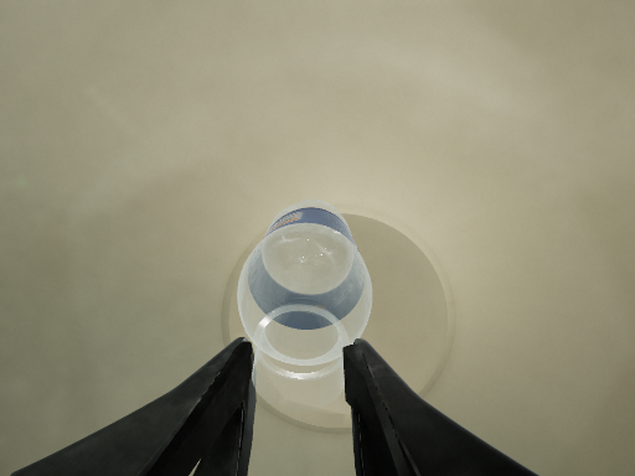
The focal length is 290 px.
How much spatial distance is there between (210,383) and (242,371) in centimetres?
1.1

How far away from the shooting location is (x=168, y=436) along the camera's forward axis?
0.109 feet

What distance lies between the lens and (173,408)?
4.1 cm

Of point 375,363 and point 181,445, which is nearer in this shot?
point 181,445

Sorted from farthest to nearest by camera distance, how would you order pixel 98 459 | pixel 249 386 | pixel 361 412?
pixel 249 386, pixel 361 412, pixel 98 459

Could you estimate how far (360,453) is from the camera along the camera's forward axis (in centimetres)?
6.2

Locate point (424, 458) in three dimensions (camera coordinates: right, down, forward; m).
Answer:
(0.016, 0.032, 0.031)

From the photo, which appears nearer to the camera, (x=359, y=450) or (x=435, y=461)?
(x=435, y=461)

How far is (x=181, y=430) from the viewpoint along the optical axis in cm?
3.6

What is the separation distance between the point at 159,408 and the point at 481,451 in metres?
0.055

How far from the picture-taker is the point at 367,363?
0.214 ft

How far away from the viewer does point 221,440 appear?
6.2cm

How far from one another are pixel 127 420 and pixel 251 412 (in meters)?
0.047

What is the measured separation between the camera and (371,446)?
62 millimetres

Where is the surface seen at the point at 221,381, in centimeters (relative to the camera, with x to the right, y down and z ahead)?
(-2.0, 3.0, 5.3)

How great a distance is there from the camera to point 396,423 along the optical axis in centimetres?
4.1

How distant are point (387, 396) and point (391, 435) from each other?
0.012 meters
